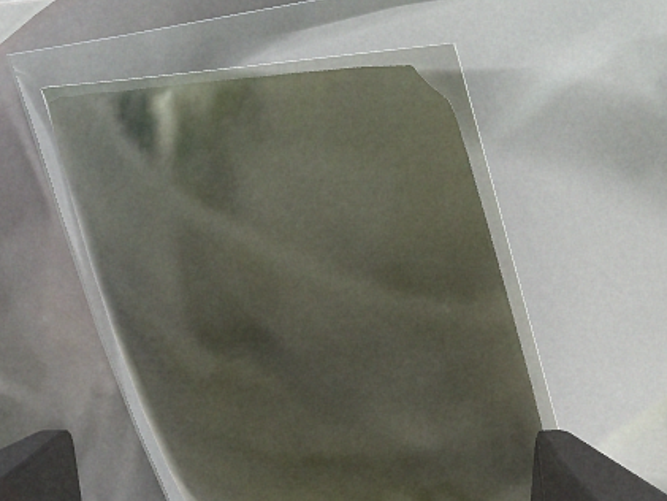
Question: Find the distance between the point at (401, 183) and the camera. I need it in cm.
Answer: 9.9 centimetres

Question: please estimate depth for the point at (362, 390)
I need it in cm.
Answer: 10.6 centimetres

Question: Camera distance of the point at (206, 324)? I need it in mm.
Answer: 107 millimetres

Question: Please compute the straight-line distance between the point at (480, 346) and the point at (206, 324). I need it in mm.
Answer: 26 millimetres

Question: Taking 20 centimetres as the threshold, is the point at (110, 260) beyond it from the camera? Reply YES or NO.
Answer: NO

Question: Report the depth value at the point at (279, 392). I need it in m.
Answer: 0.108 metres

